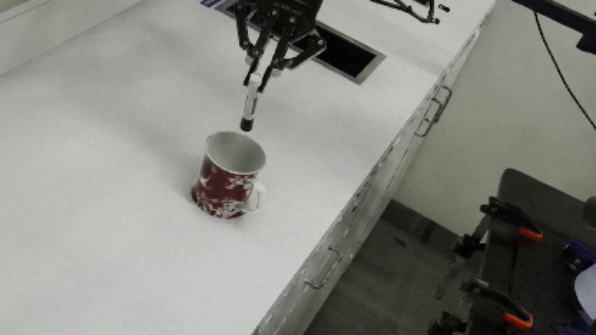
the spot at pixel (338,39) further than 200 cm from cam no
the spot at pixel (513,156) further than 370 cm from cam no
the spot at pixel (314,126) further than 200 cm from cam no
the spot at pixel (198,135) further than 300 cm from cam no
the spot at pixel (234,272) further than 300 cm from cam no
